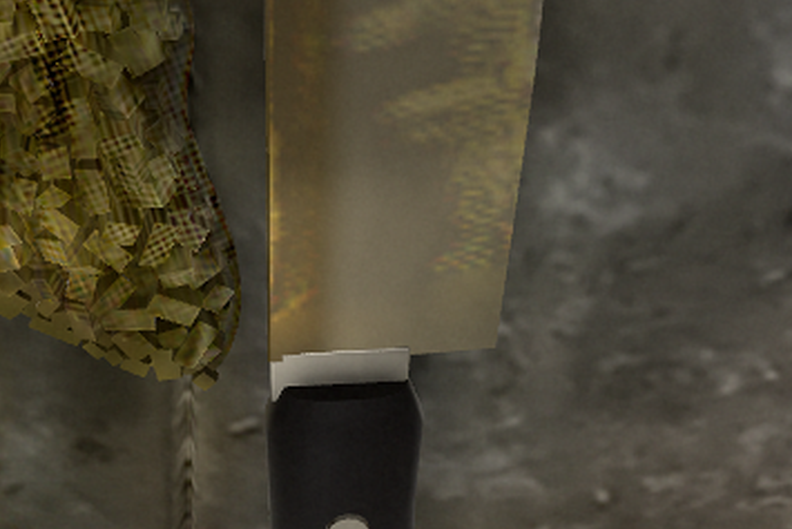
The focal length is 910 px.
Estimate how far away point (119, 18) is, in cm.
7.0
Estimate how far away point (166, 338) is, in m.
0.086
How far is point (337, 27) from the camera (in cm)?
7.0
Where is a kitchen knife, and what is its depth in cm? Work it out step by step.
Location: (451, 25)
Edges: (265, 151), (523, 151)
Size in the image = 523 - 265 = 258 px
Real size ~ 2.2 cm
Depth = focal length * real size / size in the image = 910 * 2.2 / 258 = 7.8 cm
